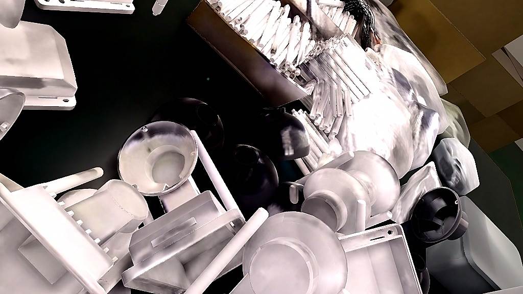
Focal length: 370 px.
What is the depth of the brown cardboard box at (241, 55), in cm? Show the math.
Physical span ~ 23.0 cm
Edges: (187, 15), (300, 98)
Span in the image = sqrt((300 - 187)**2 + (98 - 15)**2) = 140 px
Depth = focal length * physical span / span in the image = 370 * 23.0 / 140 = 60.8 cm
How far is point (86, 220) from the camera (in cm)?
27.2
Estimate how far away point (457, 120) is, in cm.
111.6
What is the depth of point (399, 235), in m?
0.35
